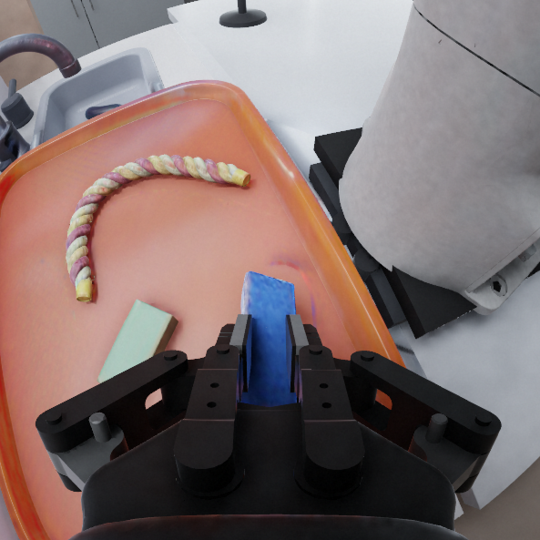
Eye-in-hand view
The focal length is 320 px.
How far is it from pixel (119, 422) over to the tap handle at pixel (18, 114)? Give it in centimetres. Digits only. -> 44.9
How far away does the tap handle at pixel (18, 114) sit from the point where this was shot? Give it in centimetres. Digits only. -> 30.5
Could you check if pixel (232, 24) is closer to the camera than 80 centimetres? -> Yes
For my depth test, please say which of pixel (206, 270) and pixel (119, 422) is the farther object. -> pixel (206, 270)
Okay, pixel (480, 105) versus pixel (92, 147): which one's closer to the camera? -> pixel (480, 105)
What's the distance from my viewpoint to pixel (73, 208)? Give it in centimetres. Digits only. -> 24.8
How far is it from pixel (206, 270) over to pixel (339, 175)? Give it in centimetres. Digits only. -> 11.9
